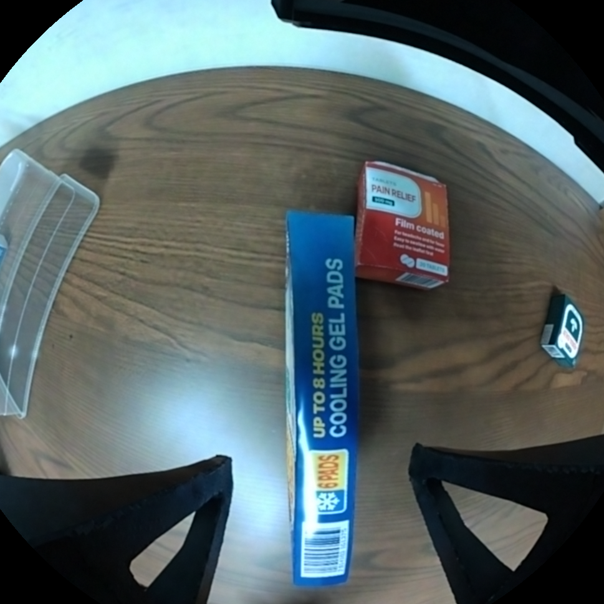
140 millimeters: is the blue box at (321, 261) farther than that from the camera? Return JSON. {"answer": false}
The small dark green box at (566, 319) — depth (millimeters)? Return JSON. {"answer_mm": 162}
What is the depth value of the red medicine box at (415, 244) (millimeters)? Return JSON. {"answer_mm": 154}
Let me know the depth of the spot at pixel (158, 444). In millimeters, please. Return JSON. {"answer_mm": 168}
